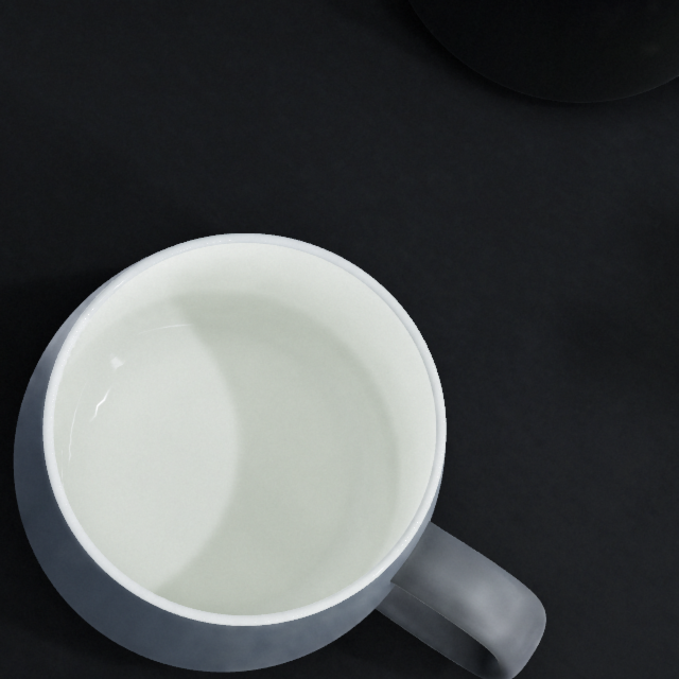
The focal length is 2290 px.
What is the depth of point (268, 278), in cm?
52.0
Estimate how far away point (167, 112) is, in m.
0.554
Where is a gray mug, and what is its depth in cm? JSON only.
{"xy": [152, 460], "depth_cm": 53.3}
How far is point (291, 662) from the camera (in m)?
0.534
